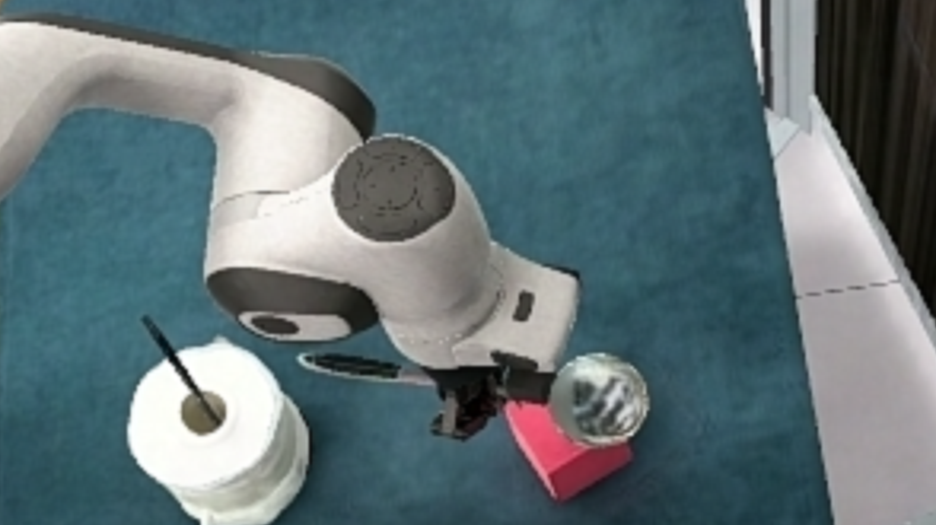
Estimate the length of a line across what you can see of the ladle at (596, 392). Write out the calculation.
Real size: about 7.1 cm
Opposite edges: (596, 353), (596, 448)
Apparent size = 448 - 353 = 95 px
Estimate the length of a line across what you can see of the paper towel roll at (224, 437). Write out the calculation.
Real size: about 15.9 cm
Opposite edges: (156, 369), (289, 502)
Apparent size = sqrt((289 - 156)^2 + (502 - 369)^2) = 188 px
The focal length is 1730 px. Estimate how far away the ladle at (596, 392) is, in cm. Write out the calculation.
Distance = focal length * real size / apparent size = 1730 * 7.1 / 95 = 129.3 cm
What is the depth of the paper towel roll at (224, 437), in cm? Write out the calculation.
Distance = focal length * real size / apparent size = 1730 * 15.9 / 188 = 146.3 cm
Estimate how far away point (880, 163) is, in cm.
203.0
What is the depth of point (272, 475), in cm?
143.4
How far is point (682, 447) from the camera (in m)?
1.424
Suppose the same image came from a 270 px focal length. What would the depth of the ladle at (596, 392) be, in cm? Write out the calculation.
Distance = focal length * real size / apparent size = 270 * 7.1 / 95 = 20.2 cm
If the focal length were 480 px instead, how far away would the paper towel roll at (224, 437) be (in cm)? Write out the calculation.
Distance = focal length * real size / apparent size = 480 * 15.9 / 188 = 40.6 cm
